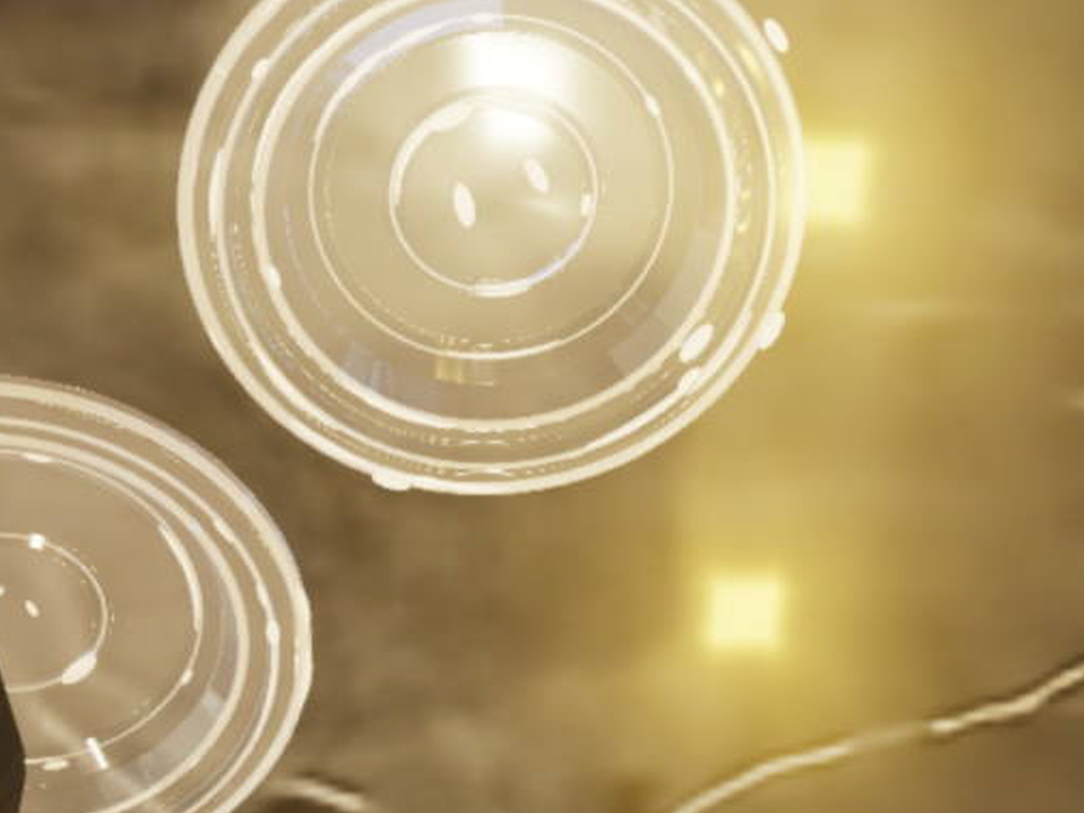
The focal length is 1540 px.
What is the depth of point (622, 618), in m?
0.26
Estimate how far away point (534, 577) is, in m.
0.25
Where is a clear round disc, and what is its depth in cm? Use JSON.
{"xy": [545, 181], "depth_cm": 21.6}
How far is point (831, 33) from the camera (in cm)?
21.6
